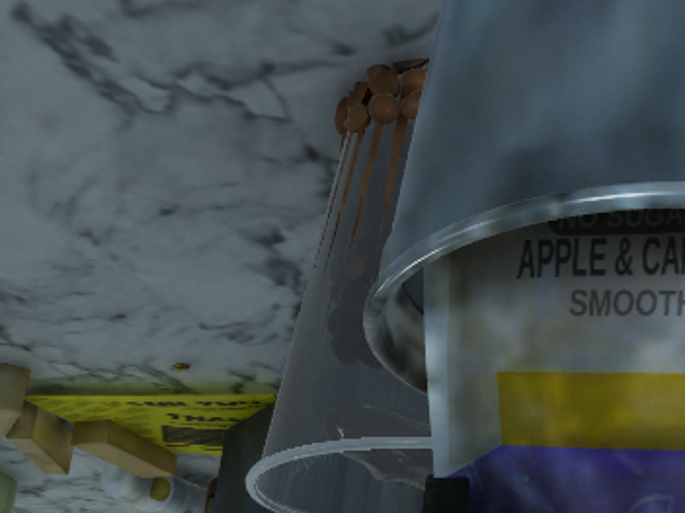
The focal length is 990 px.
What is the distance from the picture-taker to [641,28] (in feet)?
0.472

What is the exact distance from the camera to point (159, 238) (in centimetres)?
41.4

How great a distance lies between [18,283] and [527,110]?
361 millimetres

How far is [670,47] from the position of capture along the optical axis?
0.141 metres

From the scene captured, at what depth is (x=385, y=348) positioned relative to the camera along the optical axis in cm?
17.7

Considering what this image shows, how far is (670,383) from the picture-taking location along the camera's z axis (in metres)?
0.147

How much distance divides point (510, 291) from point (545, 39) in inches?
1.59

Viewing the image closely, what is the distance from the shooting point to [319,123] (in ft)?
1.095

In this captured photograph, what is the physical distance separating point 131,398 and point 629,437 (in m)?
0.454

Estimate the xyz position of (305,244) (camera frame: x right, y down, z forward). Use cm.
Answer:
(-1.4, -0.4, 40.7)

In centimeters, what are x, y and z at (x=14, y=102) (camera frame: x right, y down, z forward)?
(-10.2, -4.7, 34.2)

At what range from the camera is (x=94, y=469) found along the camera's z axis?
729 mm

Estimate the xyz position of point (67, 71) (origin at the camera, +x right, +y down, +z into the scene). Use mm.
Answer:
(-81, -55, 325)

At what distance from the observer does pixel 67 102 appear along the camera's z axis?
0.339 metres

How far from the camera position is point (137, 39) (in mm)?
308
